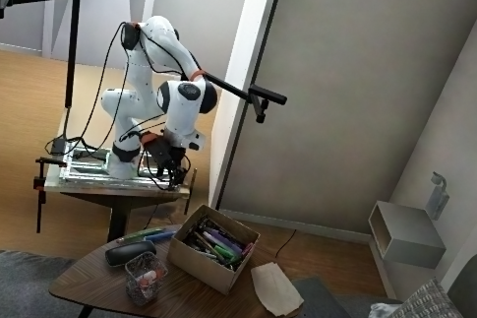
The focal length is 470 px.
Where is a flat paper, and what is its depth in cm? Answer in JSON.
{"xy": [277, 298], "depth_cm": 148.3}
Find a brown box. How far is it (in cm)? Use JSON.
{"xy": [184, 256], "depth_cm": 146.3}
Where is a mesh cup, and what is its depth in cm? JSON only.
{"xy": [137, 295], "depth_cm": 131.8}
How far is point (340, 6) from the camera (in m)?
2.546
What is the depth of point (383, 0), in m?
2.537
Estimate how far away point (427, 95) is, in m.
2.805
